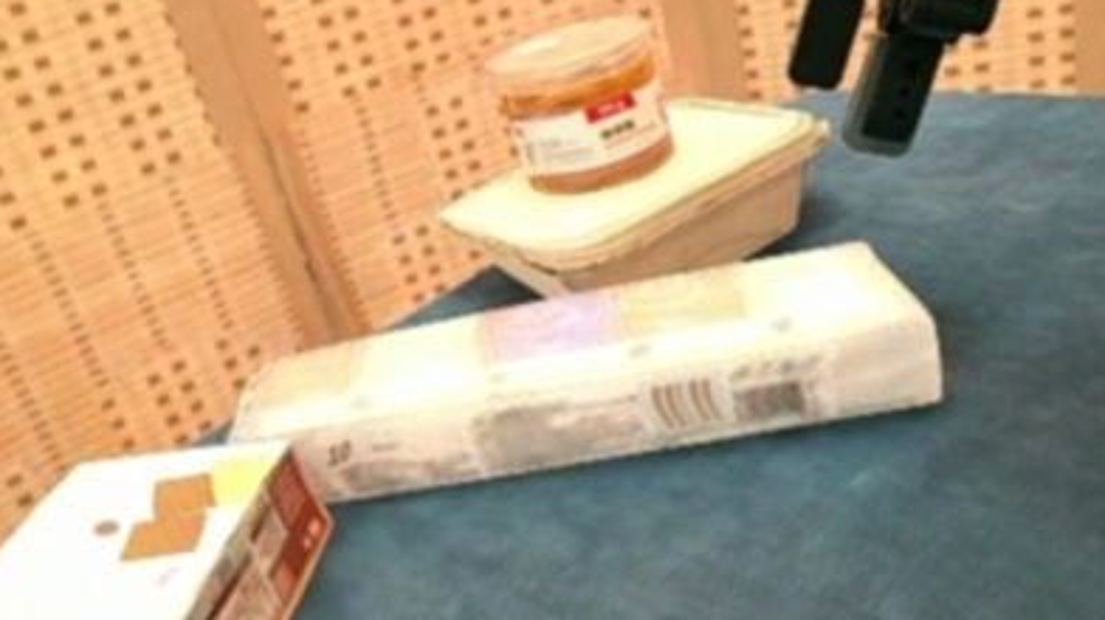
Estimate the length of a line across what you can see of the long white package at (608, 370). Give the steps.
Physical size ≈ 29.2 cm
Opposite edges: (228, 436), (930, 316)
Size in pixels = √((930 − 228)² + (436 − 316)²) = 712 px
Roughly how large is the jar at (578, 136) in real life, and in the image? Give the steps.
Physical size ≈ 8.4 cm
Opposite edges: (519, 152), (667, 113)
Size in pixels = √((667 − 519)² + (152 − 113)²) = 153 px
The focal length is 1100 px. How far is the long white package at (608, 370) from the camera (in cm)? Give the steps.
Depth = focal length × physical size / size in pixels = 1100 × 29.2 / 712 = 45.1 cm
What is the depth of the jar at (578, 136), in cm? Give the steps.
Depth = focal length × physical size / size in pixels = 1100 × 8.4 / 153 = 60.4 cm
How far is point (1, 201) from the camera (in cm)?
77.0
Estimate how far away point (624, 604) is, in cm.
38.2
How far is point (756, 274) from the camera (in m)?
0.49
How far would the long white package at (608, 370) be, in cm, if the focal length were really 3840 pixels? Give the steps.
Depth = focal length × physical size / size in pixels = 3840 × 29.2 / 712 = 157.5 cm
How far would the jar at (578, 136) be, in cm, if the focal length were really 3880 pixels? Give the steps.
Depth = focal length × physical size / size in pixels = 3880 × 8.4 / 153 = 213.0 cm
